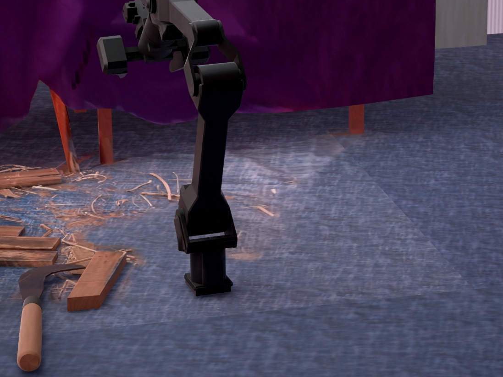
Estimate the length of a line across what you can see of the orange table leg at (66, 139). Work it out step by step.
Real size ≈ 16.0 cm
Endpoints: (56, 94), (75, 174)
Size in the image = √((75 - 56)² + (174 - 94)²) = 82 px
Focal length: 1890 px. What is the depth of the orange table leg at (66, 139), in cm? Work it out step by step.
Distance from the camera = focal length × real size / size in the image = 1890 × 16.0 / 82 = 368.8 cm
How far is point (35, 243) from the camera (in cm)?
319.4
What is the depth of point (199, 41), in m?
2.87
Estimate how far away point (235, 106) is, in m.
2.87
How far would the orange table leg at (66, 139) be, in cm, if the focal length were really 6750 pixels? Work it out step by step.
Distance from the camera = focal length × real size / size in the image = 6750 × 16.0 / 82 = 1317.1 cm
